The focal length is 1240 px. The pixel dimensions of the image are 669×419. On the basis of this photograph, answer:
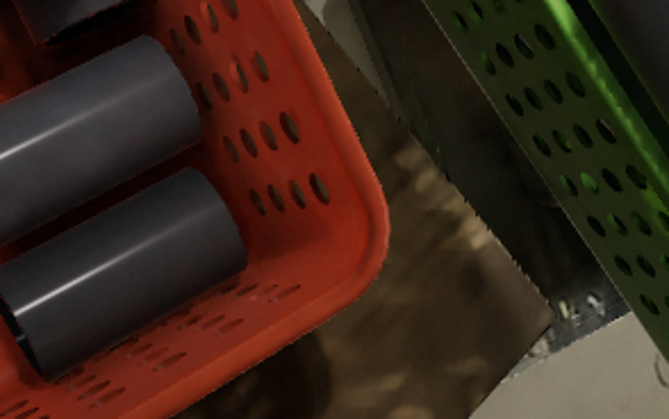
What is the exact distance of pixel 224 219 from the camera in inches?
12.01

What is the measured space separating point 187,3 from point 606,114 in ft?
0.347

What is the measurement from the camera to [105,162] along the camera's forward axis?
299 millimetres

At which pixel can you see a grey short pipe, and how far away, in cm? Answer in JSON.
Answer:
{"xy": [114, 94], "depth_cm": 29.9}

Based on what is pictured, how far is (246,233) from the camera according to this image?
0.334 m

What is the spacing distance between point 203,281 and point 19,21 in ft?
0.275

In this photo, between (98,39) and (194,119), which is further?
(98,39)

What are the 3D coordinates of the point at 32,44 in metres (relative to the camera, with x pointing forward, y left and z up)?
(0.323, 0.078, 0.043)

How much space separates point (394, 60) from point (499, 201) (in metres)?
0.067

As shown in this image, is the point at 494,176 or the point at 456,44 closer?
the point at 456,44

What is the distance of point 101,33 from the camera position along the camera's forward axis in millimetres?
329

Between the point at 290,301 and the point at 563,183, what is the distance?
0.139 meters

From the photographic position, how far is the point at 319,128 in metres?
0.259

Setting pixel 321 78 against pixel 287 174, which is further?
pixel 287 174

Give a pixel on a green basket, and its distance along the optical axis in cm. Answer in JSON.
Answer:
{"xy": [629, 187], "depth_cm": 33.2}

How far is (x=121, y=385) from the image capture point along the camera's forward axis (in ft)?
0.853

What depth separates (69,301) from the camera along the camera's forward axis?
0.953 ft

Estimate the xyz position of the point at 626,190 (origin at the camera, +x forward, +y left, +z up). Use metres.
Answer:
(0.334, -0.079, 0.005)

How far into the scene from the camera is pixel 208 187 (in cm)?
30.7
